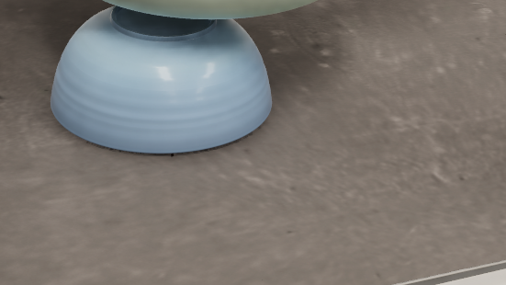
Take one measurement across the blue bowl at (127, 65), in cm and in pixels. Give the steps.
True size ≈ 12.7 cm
Opposite edges: (56, 70), (270, 96)
Apparent size = sqrt((270 - 56)^2 + (96 - 70)^2) = 216 px
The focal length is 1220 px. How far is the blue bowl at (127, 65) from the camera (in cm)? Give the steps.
Distance from the camera = focal length * true size / apparent size = 1220 * 12.7 / 216 = 71.7 cm
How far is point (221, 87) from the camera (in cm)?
71.0
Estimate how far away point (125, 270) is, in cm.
60.1
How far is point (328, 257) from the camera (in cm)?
62.9
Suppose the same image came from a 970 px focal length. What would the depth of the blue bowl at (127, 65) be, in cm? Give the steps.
Distance from the camera = focal length * true size / apparent size = 970 * 12.7 / 216 = 57.0 cm
